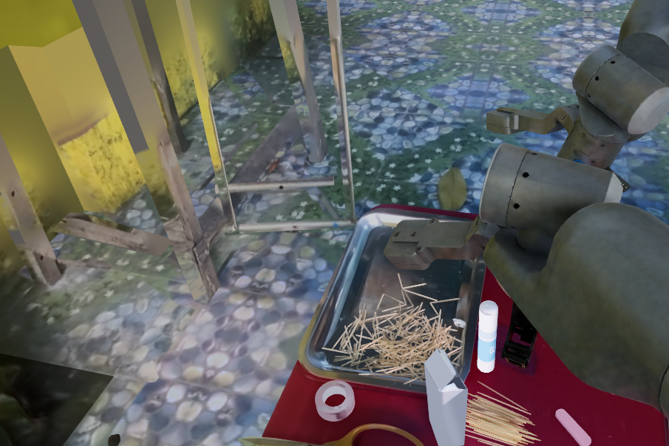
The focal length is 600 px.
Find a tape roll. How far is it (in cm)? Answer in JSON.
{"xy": [341, 385], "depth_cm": 69.9}
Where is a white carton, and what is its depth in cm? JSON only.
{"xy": [440, 378], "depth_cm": 60.3}
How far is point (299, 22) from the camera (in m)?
1.395
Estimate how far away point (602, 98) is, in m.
0.602
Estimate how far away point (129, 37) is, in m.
0.950
